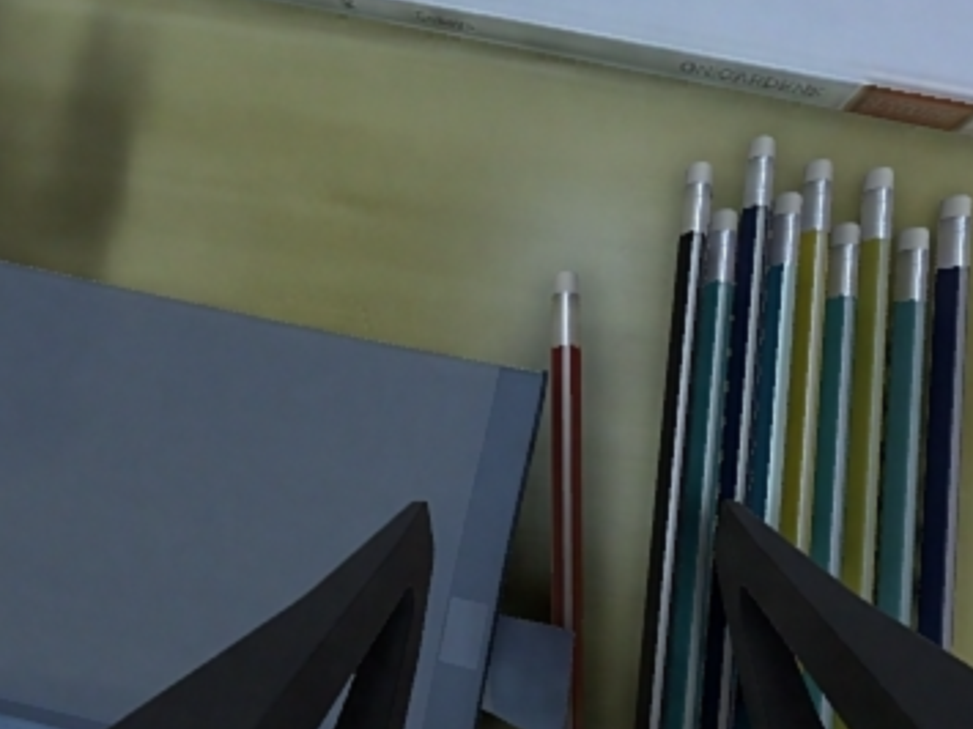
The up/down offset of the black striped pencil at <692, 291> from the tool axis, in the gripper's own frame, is 30 millimeters up.
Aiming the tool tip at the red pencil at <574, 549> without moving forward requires 1 millimeter right and 21 millimeters down.
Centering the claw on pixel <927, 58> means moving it 88 millimeters right and 81 millimeters up.
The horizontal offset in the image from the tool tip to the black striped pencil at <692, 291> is 29 millimeters right.
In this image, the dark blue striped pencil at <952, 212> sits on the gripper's right.
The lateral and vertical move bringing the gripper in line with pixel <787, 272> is 53 millimeters right and 34 millimeters up.
